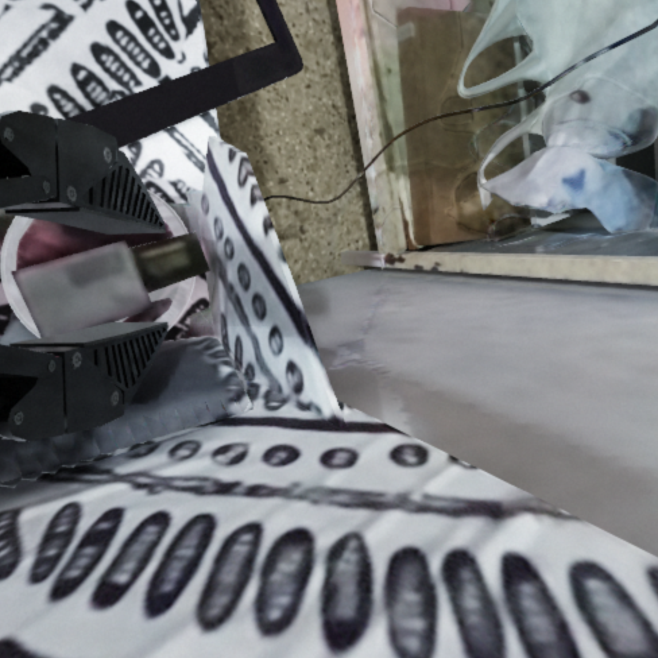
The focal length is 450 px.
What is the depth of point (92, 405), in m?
0.14
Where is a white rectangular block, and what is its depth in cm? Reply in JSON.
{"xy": [111, 279], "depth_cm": 21.9}
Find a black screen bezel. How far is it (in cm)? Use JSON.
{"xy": [131, 116], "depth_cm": 23.3}
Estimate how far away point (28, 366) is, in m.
0.11
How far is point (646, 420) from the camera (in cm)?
30.3
